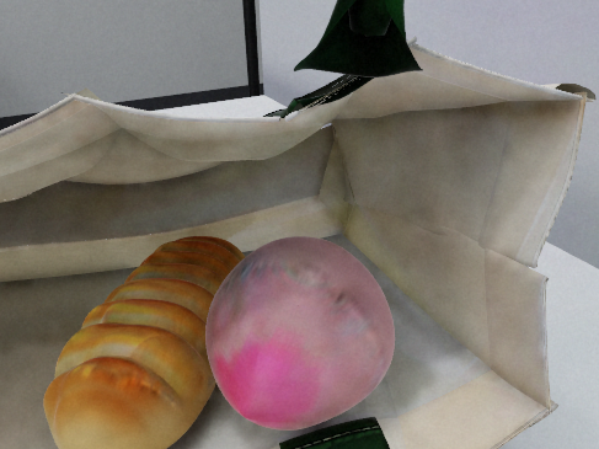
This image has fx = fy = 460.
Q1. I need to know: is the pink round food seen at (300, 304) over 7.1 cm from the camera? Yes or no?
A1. Yes.

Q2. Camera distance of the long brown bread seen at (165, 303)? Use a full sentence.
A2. The distance from the camera to the long brown bread seen at (165, 303) is 20.4 cm.

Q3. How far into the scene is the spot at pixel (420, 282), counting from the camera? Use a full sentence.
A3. From the lens, the spot at pixel (420, 282) is about 23.7 cm away.

